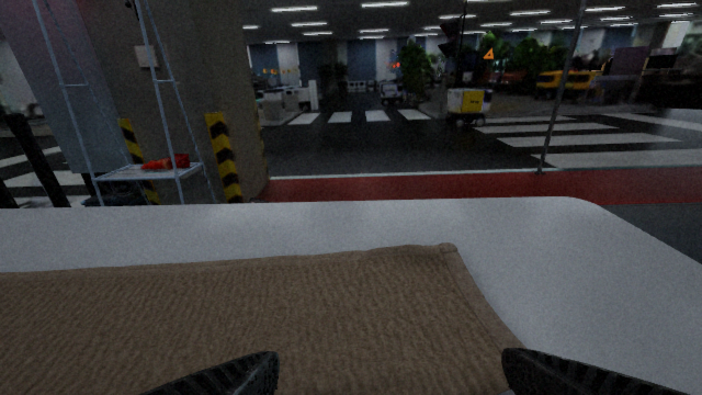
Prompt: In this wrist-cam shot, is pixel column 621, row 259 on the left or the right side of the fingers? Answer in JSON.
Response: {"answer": "right"}

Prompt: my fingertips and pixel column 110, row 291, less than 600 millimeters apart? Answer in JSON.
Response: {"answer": true}

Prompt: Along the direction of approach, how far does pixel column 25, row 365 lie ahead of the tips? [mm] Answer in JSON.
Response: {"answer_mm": 108}

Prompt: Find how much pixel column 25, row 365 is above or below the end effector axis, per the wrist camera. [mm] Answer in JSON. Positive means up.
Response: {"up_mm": -74}

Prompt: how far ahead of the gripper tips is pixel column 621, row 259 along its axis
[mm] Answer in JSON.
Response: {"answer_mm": 206}

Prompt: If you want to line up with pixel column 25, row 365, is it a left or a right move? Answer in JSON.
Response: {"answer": "left"}

